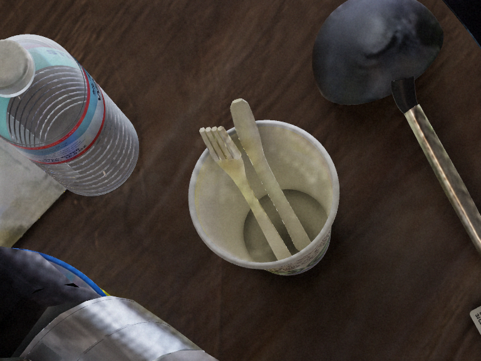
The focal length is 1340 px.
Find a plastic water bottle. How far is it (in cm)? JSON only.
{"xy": [74, 135], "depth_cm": 78.4}
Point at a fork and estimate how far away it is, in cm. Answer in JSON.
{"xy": [235, 166], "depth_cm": 78.6}
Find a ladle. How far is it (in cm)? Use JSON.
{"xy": [353, 59], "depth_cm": 83.2}
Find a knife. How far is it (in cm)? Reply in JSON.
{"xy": [245, 130], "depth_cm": 77.8}
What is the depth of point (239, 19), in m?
0.924
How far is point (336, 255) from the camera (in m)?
0.875
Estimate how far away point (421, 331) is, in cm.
85.6
